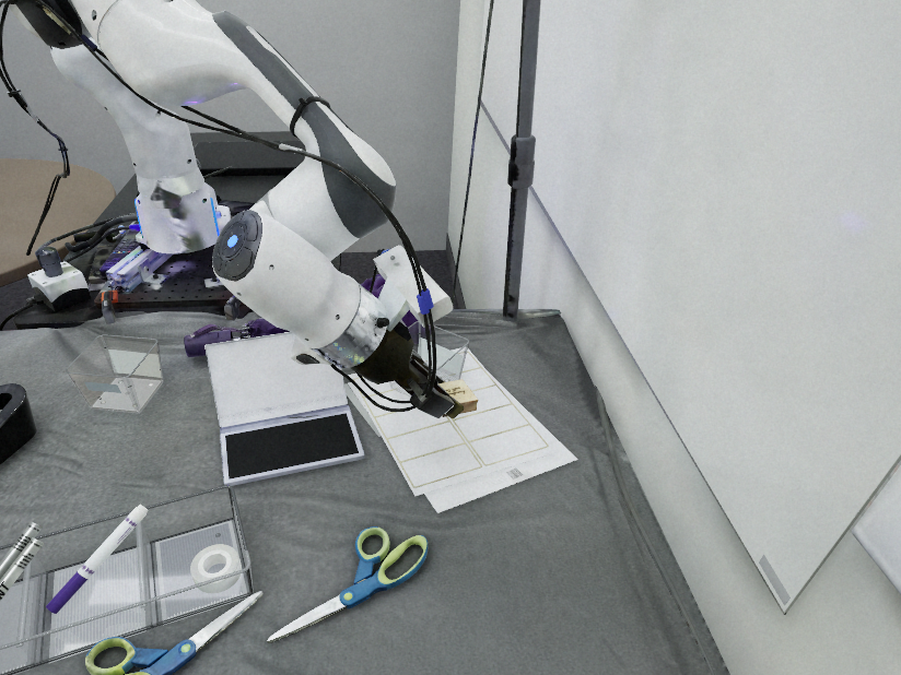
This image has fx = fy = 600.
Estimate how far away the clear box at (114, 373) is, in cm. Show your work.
Actual size ≈ 12.1 cm
Opposite edges: (111, 411), (118, 335)
Size in pixels = √((118 - 111)² + (411 - 335)²) = 76 px
Depth = focal length · actual size / size in pixels = 600 · 12.1 / 76 = 95.5 cm
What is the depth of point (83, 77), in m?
0.97
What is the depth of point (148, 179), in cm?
108.7
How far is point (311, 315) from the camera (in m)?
0.59
